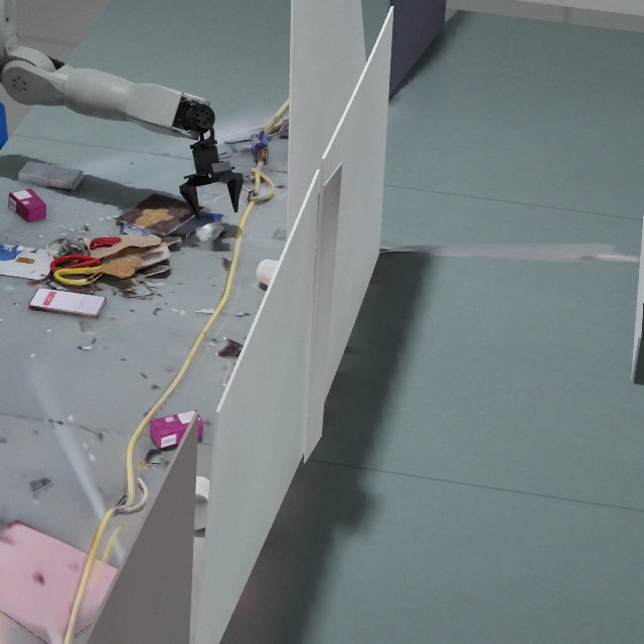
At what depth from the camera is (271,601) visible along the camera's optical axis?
3377mm

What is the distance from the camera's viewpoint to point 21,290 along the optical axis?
4226 mm

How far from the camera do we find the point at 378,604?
11.117ft

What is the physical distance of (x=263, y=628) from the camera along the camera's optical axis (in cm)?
331.4

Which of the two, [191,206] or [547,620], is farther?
[191,206]

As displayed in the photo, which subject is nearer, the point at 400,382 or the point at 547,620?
the point at 547,620

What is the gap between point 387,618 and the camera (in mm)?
3357

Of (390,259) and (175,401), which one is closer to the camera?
(175,401)

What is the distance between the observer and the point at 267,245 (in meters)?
4.469

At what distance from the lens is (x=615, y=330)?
13.906ft

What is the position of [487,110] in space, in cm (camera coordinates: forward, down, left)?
(518.1, -55.7, -43.5)

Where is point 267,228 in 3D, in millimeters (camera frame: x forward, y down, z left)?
(4536, -214, 126)

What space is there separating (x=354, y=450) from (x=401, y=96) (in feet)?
5.496

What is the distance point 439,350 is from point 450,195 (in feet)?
2.364

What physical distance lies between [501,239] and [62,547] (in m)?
1.521

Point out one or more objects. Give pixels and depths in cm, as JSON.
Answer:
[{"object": "plastic wrapper", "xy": [206, 235], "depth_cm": 442.6}, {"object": "yellow cable", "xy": [225, 296], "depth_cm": 424.1}, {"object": "brown square sheet", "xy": [146, 215], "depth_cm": 450.2}]

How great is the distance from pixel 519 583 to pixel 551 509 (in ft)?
0.781

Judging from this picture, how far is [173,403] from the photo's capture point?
3.887m
